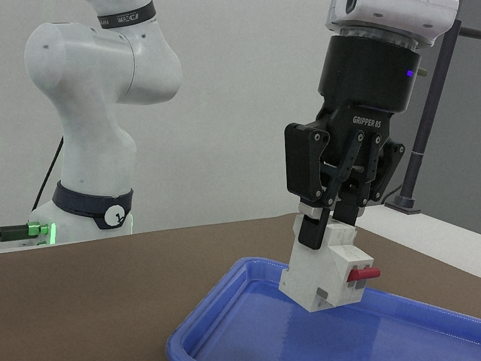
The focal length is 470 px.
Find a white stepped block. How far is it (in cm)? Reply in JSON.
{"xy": [341, 276], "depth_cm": 37.8}
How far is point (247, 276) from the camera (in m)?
0.59
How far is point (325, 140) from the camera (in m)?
0.36
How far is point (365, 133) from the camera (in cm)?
39.0
